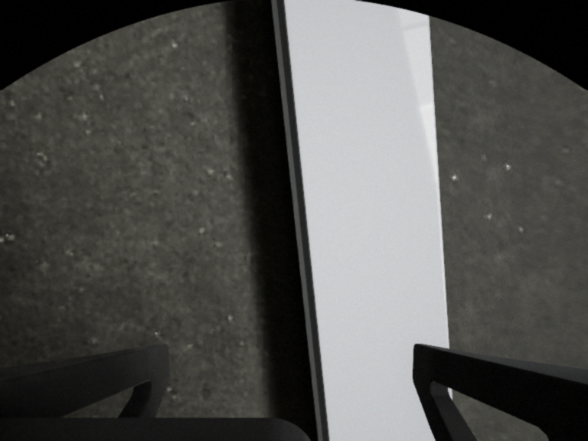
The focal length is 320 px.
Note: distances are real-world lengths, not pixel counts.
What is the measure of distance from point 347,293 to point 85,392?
0.384 feet

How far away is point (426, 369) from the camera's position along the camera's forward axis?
0.11 metres

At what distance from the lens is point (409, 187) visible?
0.17 metres

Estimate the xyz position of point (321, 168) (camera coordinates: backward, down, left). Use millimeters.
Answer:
(-156, -25, -14)

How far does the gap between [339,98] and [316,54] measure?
0.074 feet

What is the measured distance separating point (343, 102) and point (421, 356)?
0.11 meters

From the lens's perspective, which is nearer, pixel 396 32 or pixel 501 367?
pixel 501 367

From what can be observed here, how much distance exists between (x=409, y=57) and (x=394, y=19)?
1.9 centimetres

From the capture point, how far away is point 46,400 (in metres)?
0.06

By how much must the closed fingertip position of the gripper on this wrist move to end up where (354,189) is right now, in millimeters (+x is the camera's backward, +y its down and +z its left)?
(-42, -67, -31)

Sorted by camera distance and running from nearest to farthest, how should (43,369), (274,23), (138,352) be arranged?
(43,369), (138,352), (274,23)

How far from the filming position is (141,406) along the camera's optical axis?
9.9 centimetres

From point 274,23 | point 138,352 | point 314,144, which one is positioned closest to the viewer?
point 138,352

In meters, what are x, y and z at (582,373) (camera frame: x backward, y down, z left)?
(-0.060, 0.029, -0.054)

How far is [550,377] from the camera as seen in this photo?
58mm

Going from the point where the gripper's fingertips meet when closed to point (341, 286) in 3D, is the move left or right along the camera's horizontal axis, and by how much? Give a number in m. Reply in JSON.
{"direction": "right", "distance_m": 0.025}

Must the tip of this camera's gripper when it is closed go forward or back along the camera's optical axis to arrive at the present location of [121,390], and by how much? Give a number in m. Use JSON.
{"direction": "back", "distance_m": 0.032}

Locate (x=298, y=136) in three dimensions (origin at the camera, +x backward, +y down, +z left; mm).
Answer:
(-153, -40, -2)

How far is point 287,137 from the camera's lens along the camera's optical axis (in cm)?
18.0

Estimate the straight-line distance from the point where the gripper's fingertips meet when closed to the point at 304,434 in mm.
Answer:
81

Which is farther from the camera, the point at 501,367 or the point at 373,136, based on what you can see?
the point at 373,136

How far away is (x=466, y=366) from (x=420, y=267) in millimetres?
90

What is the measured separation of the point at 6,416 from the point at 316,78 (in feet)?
0.50

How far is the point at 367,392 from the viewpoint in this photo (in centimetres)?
17.0

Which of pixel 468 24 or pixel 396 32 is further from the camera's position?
pixel 396 32

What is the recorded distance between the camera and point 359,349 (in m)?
0.17

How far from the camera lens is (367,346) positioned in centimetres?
16.8
